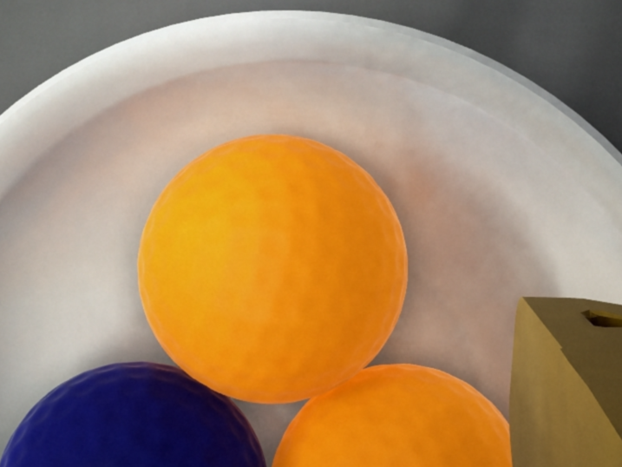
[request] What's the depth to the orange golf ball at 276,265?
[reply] ~13.1 centimeters.
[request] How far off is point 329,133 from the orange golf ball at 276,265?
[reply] ~3.3 centimeters.
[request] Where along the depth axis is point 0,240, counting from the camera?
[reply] ~14.5 centimeters.
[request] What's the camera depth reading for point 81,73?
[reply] ~12.8 centimeters.
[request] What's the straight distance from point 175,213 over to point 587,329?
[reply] ~7.7 centimeters.
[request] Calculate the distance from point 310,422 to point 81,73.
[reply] ~5.7 centimeters.
